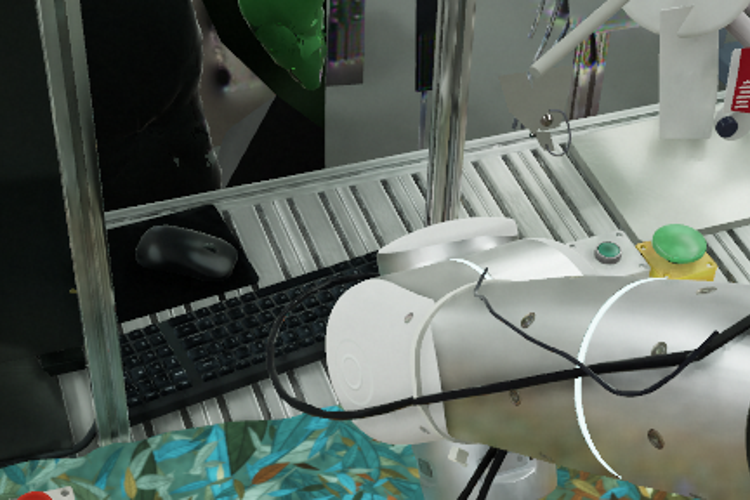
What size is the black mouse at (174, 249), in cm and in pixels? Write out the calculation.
True span ≈ 11.2 cm
Edges: (139, 242), (235, 263)
Apparent span = √((235 − 139)² + (263 − 242)²) = 98 px
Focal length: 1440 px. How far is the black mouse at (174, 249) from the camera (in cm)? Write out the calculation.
Distance = focal length × true span / apparent span = 1440 × 11.2 / 98 = 164.6 cm
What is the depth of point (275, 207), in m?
1.730
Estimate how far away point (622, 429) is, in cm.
64.6
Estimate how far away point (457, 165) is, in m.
1.554
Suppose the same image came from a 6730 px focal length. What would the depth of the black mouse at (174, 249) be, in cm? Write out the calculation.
Distance = focal length × true span / apparent span = 6730 × 11.2 / 98 = 769.1 cm
